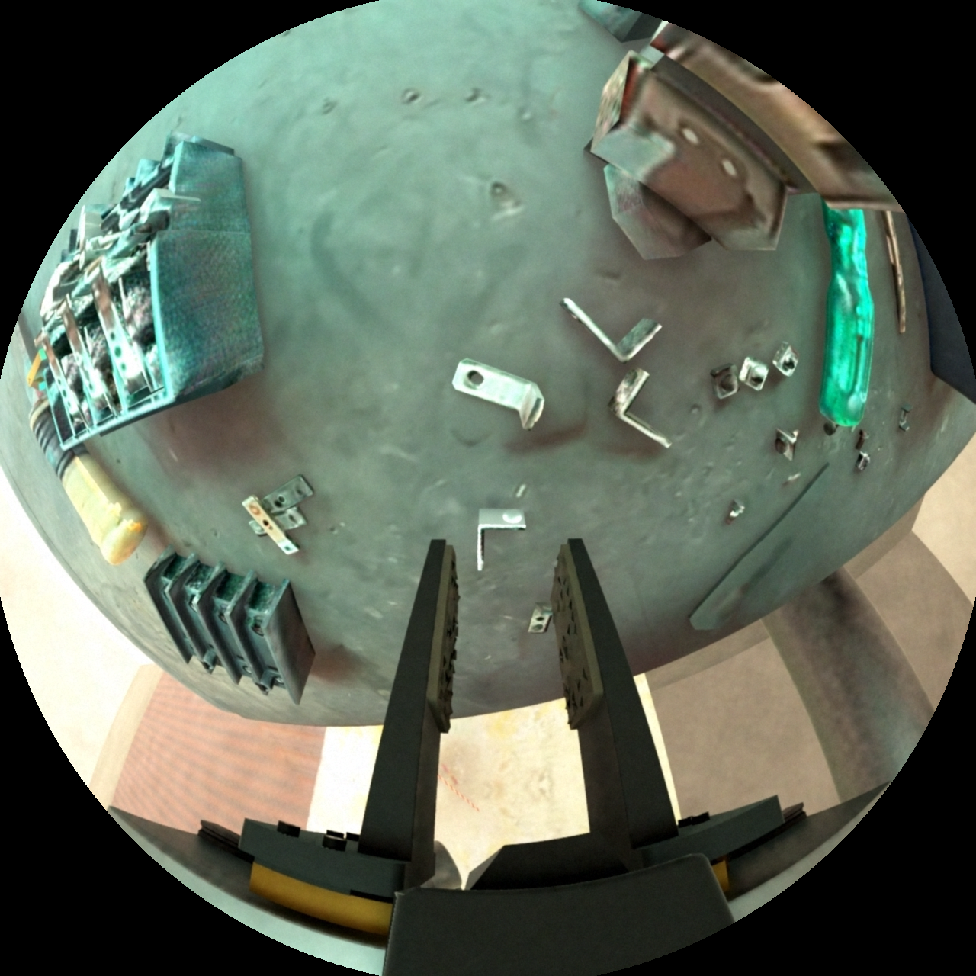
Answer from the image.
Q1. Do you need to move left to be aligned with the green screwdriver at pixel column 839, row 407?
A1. no

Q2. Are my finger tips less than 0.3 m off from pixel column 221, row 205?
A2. yes

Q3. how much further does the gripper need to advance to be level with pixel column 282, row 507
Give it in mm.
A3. Around 22 mm to go.

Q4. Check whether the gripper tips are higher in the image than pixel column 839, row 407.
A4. No.

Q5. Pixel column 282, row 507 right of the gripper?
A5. no

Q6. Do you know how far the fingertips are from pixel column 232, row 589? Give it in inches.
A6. It's 5.3 in.

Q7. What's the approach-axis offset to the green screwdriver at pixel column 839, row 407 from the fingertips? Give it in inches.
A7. Close to 0.3 in.

